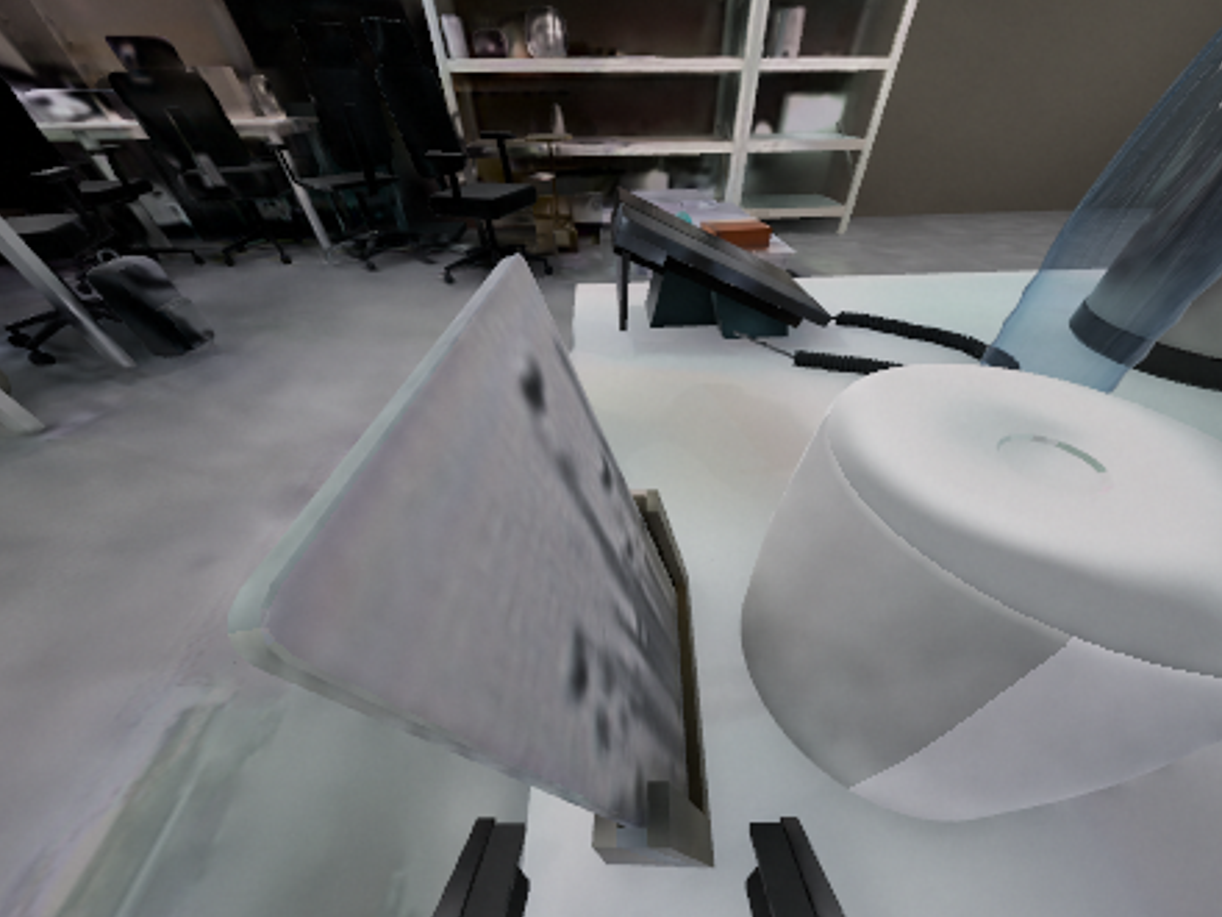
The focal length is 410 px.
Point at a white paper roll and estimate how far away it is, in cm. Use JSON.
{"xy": [1126, 604], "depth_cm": 7.0}
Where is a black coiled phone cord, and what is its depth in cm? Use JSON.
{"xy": [937, 334], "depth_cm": 35.5}
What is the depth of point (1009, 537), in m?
0.081
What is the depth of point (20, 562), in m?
1.144
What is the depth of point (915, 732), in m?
0.097
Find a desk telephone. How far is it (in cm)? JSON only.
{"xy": [670, 287], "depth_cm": 36.8}
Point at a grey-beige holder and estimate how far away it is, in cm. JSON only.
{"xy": [620, 843], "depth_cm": 8.4}
